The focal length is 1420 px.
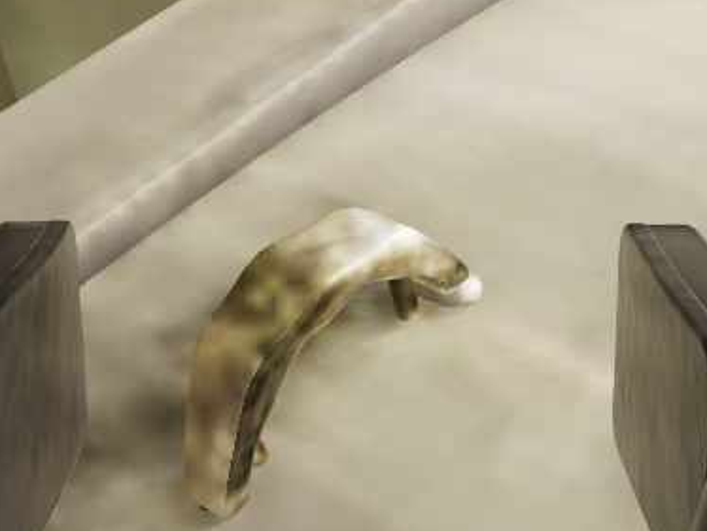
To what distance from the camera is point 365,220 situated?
0.17 meters

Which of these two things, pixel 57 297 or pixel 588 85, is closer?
pixel 57 297

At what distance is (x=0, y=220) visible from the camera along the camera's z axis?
0.622 ft

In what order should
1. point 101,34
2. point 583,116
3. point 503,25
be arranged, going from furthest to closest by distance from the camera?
1. point 101,34
2. point 503,25
3. point 583,116

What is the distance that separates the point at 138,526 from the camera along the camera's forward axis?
0.15 metres

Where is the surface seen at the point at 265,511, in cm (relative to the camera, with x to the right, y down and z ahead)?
(-0.9, 2.6, 15.2)

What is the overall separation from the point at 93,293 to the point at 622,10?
0.10 metres

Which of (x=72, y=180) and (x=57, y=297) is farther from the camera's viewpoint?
(x=72, y=180)

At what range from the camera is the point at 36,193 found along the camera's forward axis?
0.19 meters

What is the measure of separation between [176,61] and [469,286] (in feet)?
0.22

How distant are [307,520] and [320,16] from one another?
0.319 ft

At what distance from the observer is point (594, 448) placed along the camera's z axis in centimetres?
15.3

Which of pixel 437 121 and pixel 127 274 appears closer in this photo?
pixel 127 274

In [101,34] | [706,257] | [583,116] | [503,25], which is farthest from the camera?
[101,34]

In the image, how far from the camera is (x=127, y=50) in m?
0.22

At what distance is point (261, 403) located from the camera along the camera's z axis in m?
0.15

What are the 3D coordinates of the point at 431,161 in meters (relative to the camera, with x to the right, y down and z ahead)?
(0.011, -0.015, 0.199)

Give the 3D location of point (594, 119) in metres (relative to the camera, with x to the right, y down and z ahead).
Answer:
(0.035, -0.021, 0.205)

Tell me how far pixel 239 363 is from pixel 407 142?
62mm

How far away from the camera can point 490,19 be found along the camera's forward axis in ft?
0.76

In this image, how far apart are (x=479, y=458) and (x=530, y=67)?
84mm

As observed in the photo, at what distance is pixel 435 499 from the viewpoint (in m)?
0.15

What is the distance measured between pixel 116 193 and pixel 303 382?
0.141 feet
